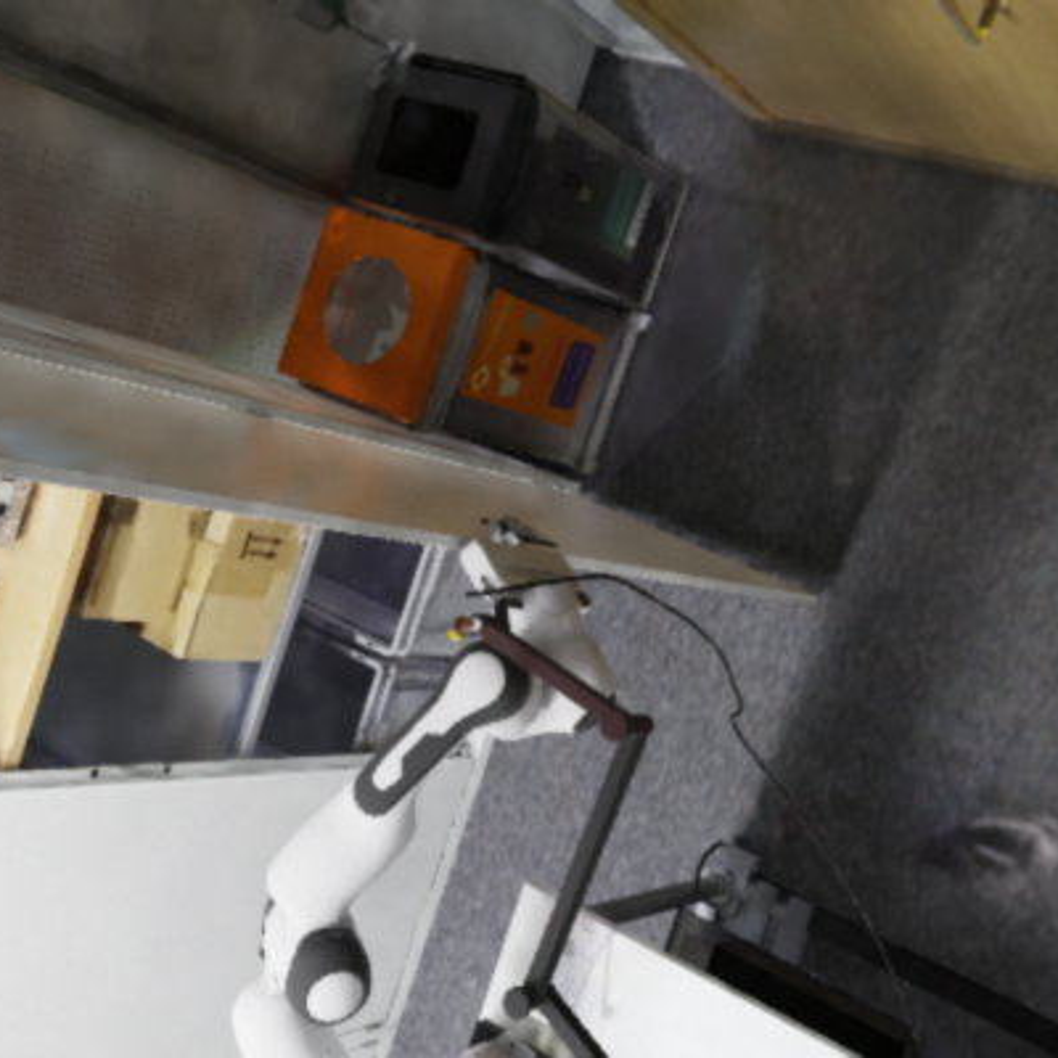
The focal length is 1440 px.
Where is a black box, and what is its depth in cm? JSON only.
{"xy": [472, 204], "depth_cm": 254.3}
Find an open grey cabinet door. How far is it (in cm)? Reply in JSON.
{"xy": [191, 443], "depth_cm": 172.7}
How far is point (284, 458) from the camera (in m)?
1.901
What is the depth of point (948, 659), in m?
2.747
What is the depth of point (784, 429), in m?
2.960
